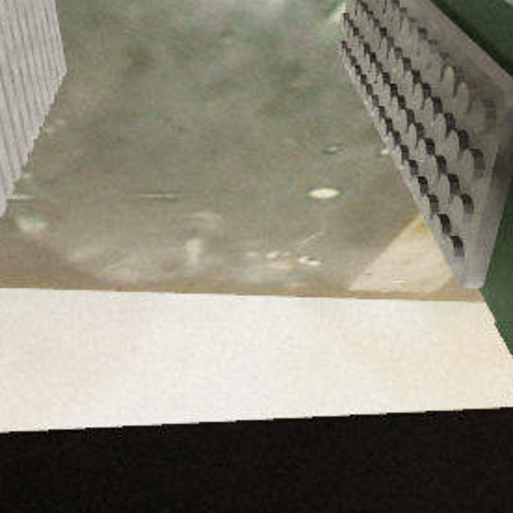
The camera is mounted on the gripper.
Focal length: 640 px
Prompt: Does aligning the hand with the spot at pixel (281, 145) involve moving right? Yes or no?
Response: Yes.

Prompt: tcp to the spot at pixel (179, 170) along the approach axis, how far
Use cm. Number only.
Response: 9.1

